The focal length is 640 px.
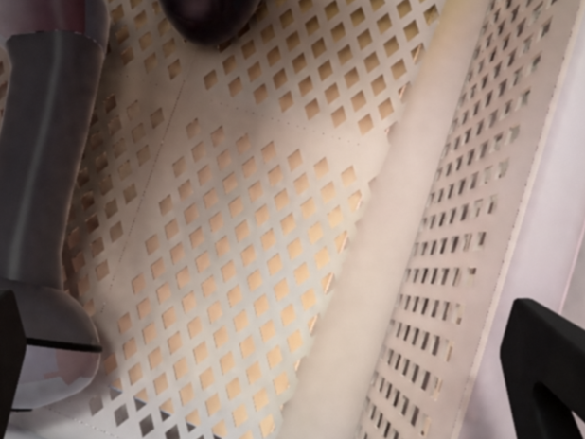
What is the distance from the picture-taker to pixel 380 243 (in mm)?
271

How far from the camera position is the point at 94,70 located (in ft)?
0.908

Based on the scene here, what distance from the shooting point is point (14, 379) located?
0.113 m

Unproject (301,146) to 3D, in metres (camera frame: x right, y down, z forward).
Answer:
(0.004, -0.033, 0.289)

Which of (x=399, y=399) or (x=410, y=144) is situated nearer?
(x=399, y=399)

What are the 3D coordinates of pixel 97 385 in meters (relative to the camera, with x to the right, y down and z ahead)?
(-0.088, 0.075, 0.286)

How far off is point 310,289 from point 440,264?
0.083 meters

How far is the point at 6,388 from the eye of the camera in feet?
0.358

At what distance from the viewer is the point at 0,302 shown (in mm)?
106

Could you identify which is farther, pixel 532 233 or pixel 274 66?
pixel 274 66

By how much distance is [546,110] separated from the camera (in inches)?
6.43

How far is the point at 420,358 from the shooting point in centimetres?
20.0

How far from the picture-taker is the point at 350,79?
0.294 meters

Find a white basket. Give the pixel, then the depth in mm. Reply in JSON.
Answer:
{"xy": [66, 431], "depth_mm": 285}

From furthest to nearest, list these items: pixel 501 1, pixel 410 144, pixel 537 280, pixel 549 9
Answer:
1. pixel 410 144
2. pixel 501 1
3. pixel 549 9
4. pixel 537 280

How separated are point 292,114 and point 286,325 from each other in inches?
3.75

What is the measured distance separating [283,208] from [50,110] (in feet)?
0.351

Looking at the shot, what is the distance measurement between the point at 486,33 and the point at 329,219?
0.330ft
